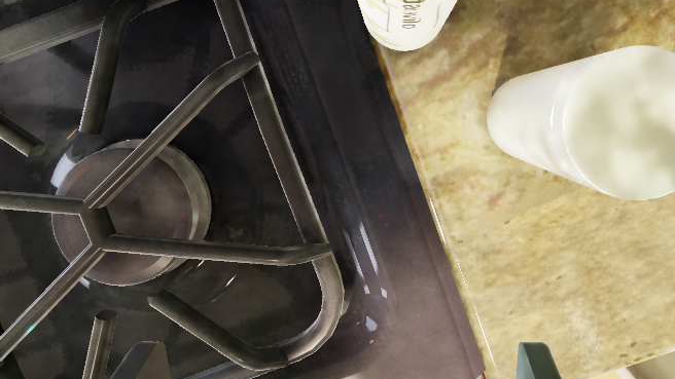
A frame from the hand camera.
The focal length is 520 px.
The planar move that aligns the end effector with the grate at (120, 7) is 5 in to the left and 3 in up.
Measured left/right from the fingertips, the point at (331, 141) sits 1 in to the left.
To aim directly at the point at (391, 76), the end effector must shift, in its own camera frame, up.
